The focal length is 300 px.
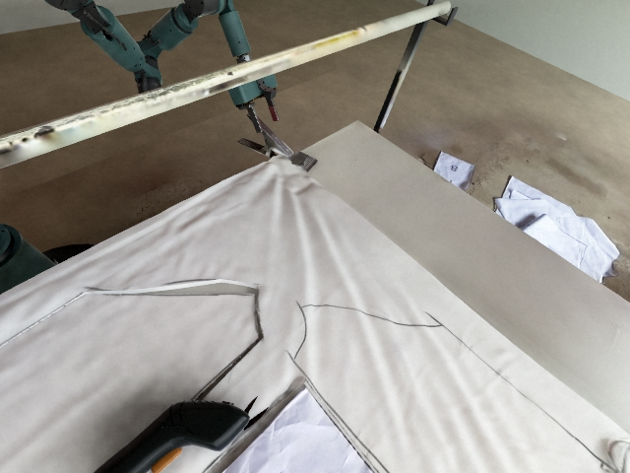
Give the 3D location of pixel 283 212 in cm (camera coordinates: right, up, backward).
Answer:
(-7.8, 5.9, -72.6)

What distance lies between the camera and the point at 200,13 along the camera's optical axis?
612 millimetres

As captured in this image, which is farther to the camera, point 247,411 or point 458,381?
point 458,381

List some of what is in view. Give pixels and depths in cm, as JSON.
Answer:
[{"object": "rusty white bar", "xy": [134, 105], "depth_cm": 34.5}, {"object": "black electric scissors", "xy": [144, 451], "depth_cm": 39.7}, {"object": "metal spring clamp", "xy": [270, 138], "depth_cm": 83.0}]

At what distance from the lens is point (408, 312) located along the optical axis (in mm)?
619

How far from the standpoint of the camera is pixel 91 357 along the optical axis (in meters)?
0.495

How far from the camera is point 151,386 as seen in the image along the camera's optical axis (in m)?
0.484

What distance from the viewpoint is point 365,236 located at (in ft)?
2.360

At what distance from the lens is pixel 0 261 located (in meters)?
0.697

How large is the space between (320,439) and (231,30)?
2.737ft

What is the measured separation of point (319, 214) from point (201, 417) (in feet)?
1.556

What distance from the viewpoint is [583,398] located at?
0.571 meters

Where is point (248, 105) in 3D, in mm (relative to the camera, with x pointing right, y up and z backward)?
(-162, 318, -728)

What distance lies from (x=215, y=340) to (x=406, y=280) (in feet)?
1.365

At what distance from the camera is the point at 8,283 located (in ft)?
2.397

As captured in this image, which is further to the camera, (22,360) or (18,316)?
(18,316)

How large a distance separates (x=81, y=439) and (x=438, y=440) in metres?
0.549

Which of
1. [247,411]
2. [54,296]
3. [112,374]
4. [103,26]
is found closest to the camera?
[247,411]
